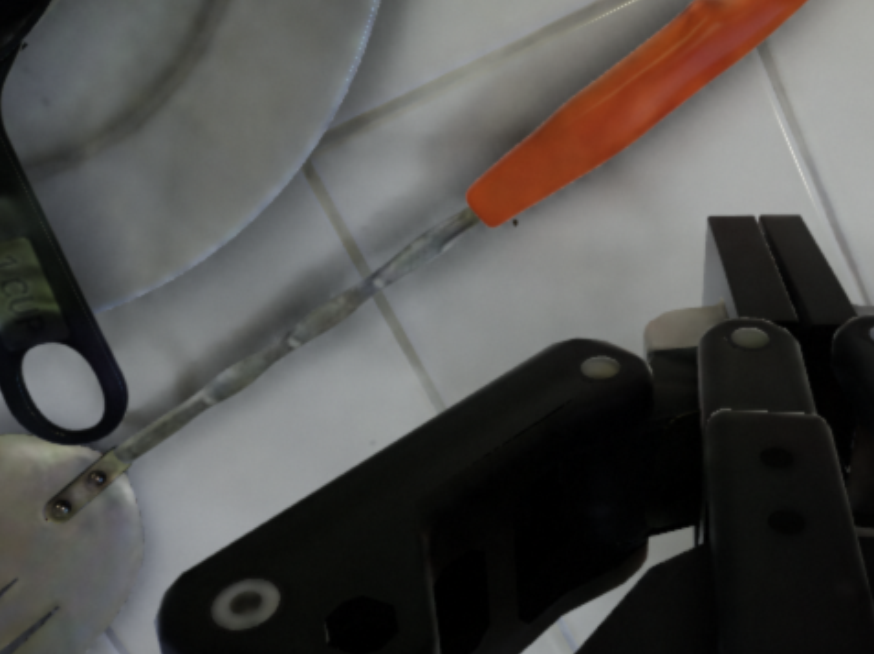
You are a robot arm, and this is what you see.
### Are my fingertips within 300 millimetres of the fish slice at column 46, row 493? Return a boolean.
true

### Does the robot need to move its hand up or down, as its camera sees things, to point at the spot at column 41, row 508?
down

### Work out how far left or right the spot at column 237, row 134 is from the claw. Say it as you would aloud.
left by one hundred two millimetres

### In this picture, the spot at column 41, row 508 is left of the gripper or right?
left

